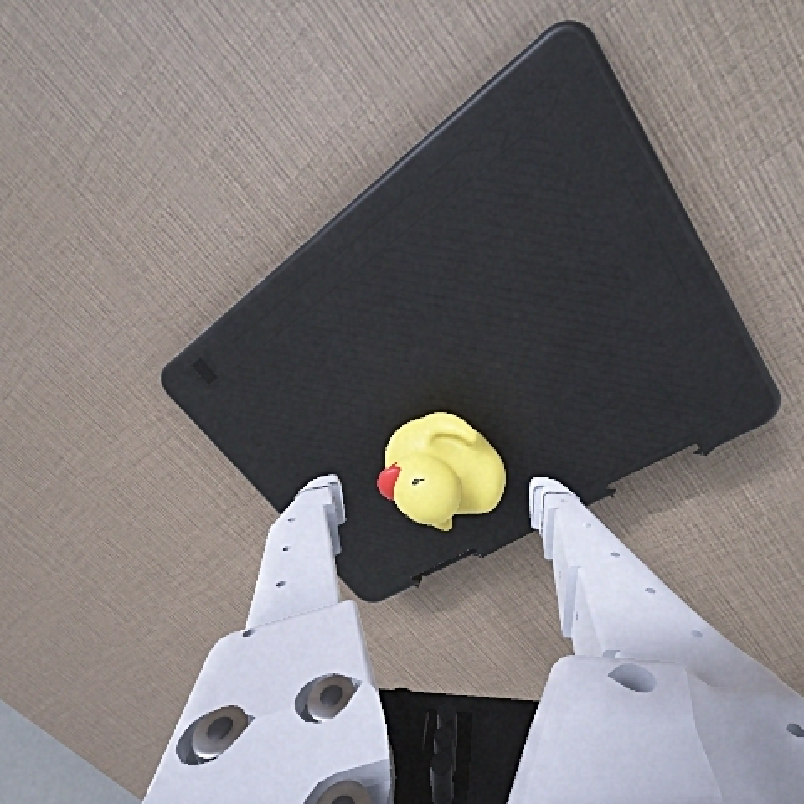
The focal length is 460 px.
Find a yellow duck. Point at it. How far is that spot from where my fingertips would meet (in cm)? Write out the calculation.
Where the fingertips would meet: pixel (480, 487), depth ≈ 12.2 cm
Yellow duck: pixel (438, 459), depth ≈ 11.6 cm
Forward = object depth − fingertip depth = 11.6 − 12.2 = -0.6 cm
Right of the fingertips ≈ -1.1 cm
Down from the fingertips ≈ -0.8 cm
Straight-line distance = √(forward² + right² + down²) = √((-0.6)² + (-1.1)² + (-0.8)²) = 1.5 cm
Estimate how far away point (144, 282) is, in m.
0.15
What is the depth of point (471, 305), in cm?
11.9
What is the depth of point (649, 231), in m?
0.11
